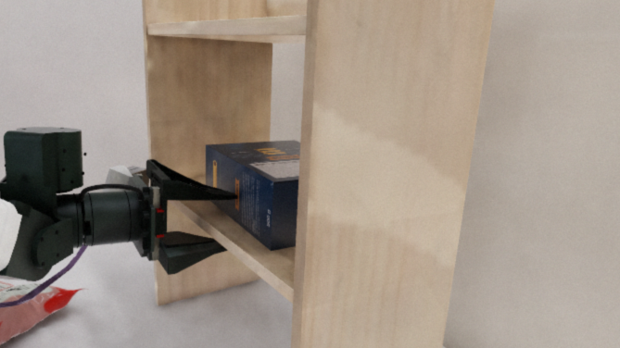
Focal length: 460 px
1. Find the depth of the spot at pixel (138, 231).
roughly 0.490 m
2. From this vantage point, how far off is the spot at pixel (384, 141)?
roughly 0.382 m
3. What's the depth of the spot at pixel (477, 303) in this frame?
roughly 0.617 m
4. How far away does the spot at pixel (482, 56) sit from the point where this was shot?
roughly 0.433 m
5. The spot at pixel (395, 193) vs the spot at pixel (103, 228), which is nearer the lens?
the spot at pixel (395, 193)
